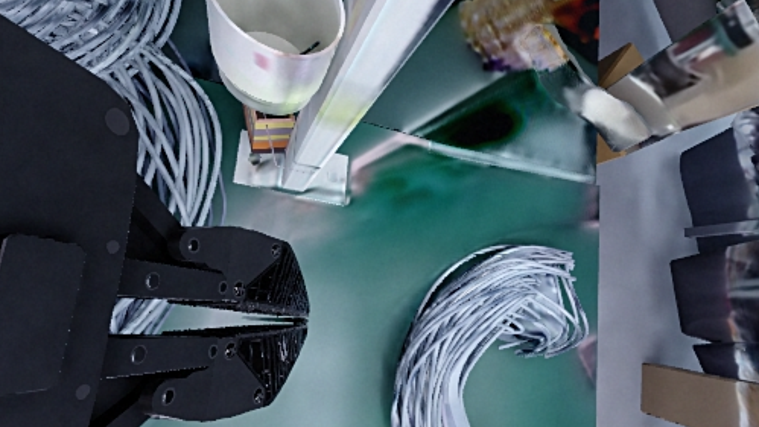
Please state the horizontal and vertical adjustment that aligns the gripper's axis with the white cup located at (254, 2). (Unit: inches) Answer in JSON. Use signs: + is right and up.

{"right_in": -3, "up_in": 9}

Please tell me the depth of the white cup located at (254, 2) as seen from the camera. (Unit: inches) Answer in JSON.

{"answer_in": 11}

